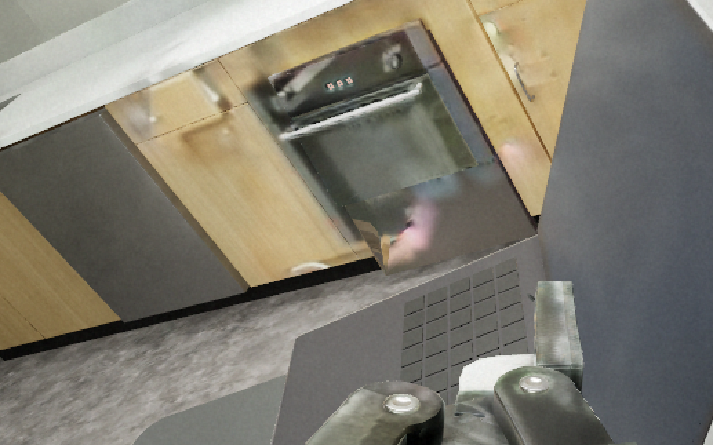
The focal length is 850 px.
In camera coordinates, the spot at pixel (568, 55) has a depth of 1.992 m.
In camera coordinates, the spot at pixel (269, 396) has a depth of 0.903 m.
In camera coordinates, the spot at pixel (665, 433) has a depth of 0.306 m.
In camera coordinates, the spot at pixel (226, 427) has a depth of 0.899 m.
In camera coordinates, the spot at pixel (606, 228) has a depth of 0.424 m.
